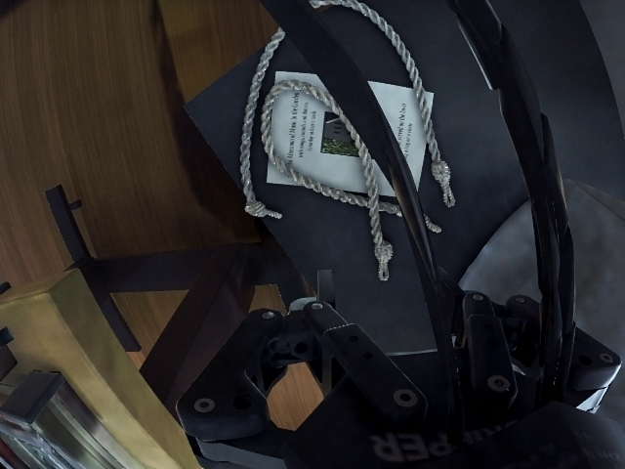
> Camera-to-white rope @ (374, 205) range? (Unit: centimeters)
34.9
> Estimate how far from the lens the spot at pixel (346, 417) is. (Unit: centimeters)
6.9
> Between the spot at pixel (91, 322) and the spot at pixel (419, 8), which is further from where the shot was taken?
spot at pixel (419, 8)
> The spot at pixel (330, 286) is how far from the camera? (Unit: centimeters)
14.0
